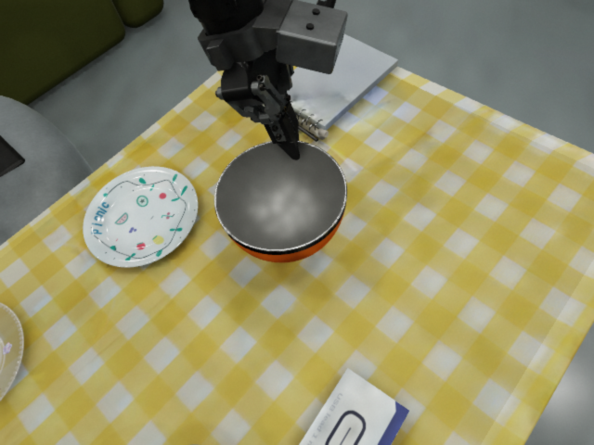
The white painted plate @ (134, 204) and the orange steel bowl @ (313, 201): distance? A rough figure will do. ~9 in.
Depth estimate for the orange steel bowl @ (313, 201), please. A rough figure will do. ~17 in.
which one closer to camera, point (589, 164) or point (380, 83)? Point (589, 164).
